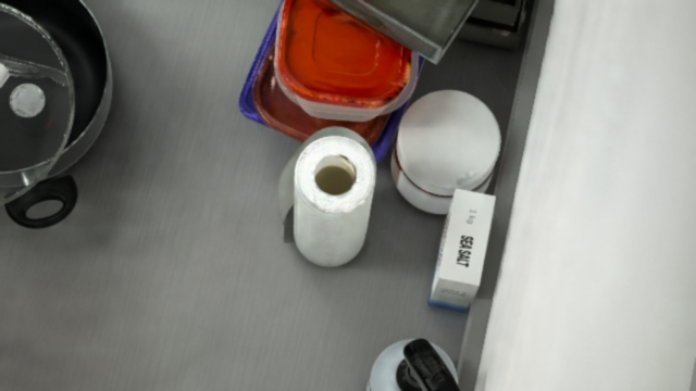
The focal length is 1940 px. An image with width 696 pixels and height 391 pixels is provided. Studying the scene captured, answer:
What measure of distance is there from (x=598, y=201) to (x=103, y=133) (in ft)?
3.688

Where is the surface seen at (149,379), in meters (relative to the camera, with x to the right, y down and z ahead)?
(-0.227, 0.211, 2.221)

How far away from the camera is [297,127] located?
2207mm

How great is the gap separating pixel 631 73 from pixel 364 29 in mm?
915

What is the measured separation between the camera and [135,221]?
2.265 metres

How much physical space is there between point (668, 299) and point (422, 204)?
4.517ft

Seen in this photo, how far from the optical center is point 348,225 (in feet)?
6.747

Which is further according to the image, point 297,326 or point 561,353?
point 297,326

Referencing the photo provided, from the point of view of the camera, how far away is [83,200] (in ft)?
7.444

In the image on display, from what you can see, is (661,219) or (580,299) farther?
(580,299)

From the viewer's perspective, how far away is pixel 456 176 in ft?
7.079

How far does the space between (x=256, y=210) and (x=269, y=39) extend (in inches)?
7.93

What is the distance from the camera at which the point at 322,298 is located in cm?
224.9

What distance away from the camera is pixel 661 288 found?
897 mm

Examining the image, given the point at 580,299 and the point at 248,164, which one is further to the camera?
the point at 248,164

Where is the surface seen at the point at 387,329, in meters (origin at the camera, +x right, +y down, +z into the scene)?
(0.046, 0.155, 2.243)

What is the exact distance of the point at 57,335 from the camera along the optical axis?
2.231m
